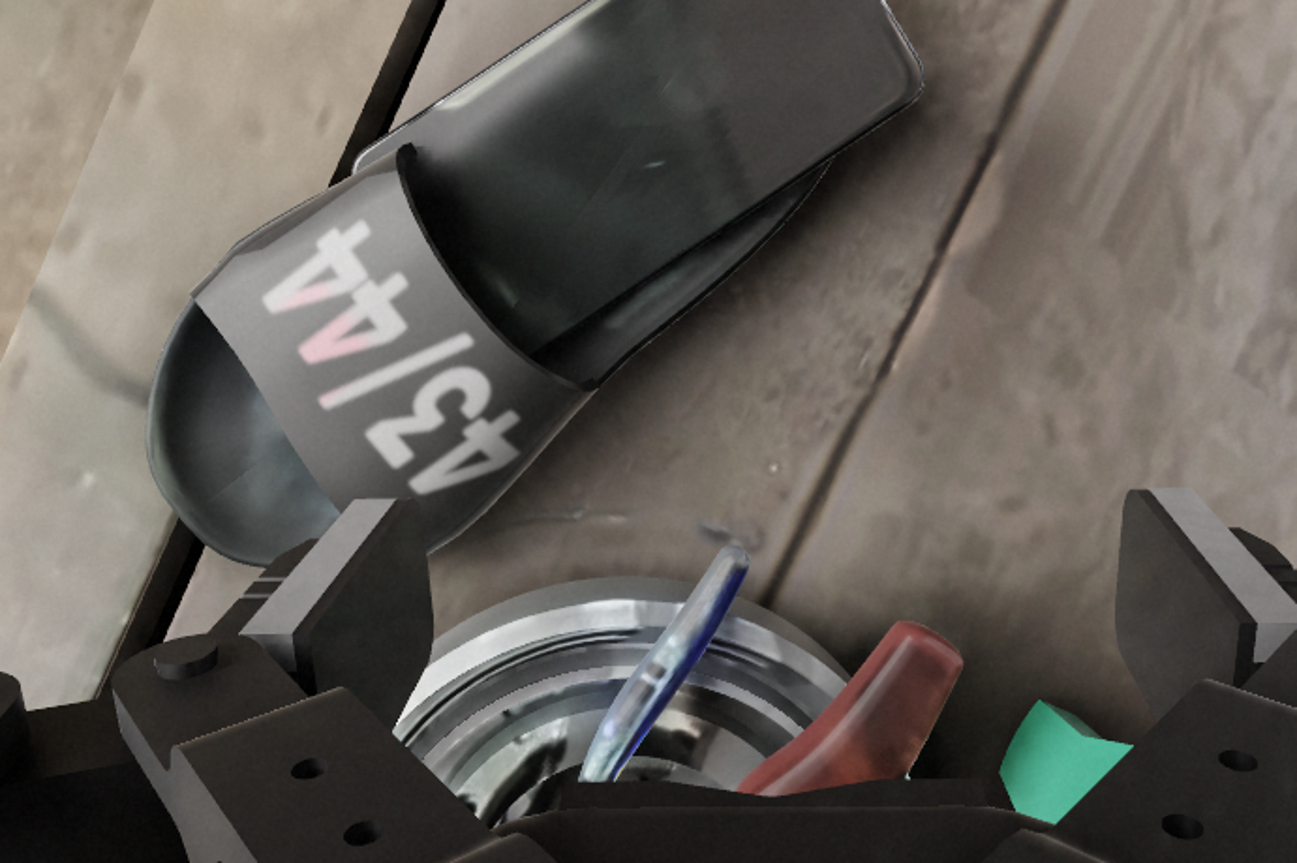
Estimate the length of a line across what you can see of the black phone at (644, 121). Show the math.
Physical span ≈ 7.1 cm
Edge pixels: (571, 11), (718, 232)
Span in pixels = √((718 - 571)² + (232 - 11)²) = 265 px
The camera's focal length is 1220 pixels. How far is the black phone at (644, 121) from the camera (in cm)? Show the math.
Depth = focal length · physical span / span in pixels = 1220 · 7.1 / 265 = 32.7 cm
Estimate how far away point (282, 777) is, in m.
0.081
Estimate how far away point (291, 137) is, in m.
0.356
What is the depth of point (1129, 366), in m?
0.395
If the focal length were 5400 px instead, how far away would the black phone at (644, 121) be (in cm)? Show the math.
Depth = focal length · physical span / span in pixels = 5400 · 7.1 / 265 = 144.7 cm
